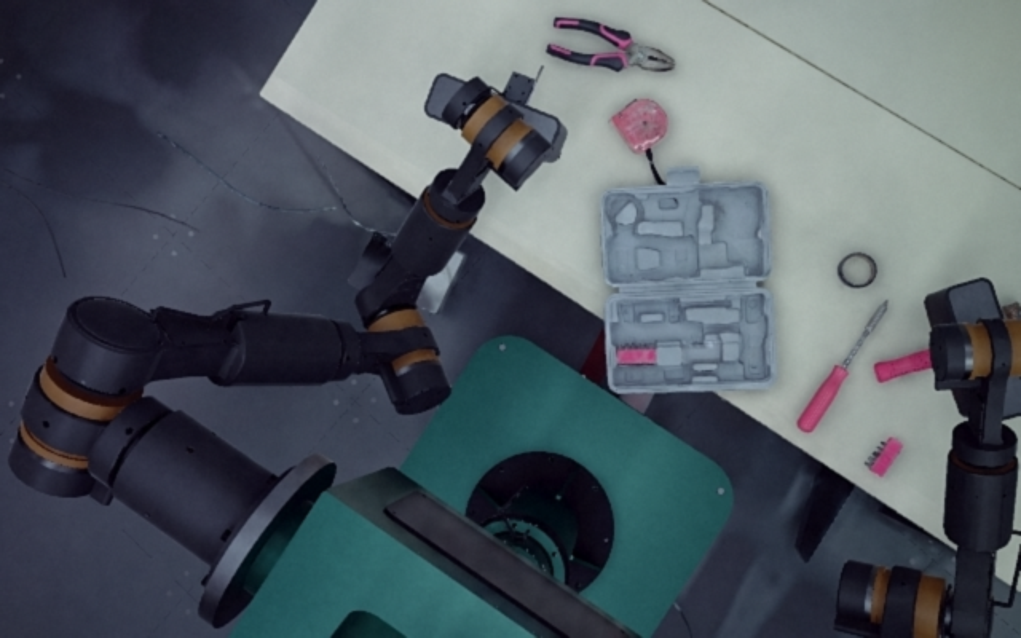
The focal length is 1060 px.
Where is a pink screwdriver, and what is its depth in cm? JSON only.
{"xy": [804, 425], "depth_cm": 123.1}
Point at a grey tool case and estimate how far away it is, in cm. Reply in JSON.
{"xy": [709, 337], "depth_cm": 126.0}
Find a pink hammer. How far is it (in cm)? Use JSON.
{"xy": [895, 364], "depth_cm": 123.4}
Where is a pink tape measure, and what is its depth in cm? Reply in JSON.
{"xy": [645, 129], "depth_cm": 127.8}
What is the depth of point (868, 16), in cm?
127.7
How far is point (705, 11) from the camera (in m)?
1.30
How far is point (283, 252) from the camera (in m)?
2.11
